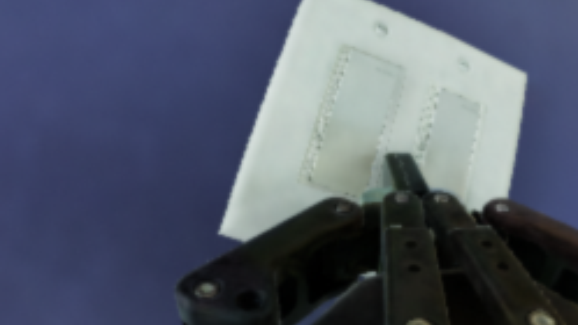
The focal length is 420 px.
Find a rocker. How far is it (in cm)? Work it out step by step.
Location: (358, 96)
Opposite edges: (335, 189), (375, 59)
Apparent size = sqrt((375 - 335)**2 + (189 - 59)**2) = 136 px
Real size ~ 6.1 cm
Distance = focal length * real size / apparent size = 420 * 6.1 / 136 = 18.8 cm
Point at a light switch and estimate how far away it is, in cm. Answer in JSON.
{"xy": [395, 40], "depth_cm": 19.1}
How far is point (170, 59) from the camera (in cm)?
16.7
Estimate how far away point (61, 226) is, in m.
0.145
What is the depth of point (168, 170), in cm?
16.1
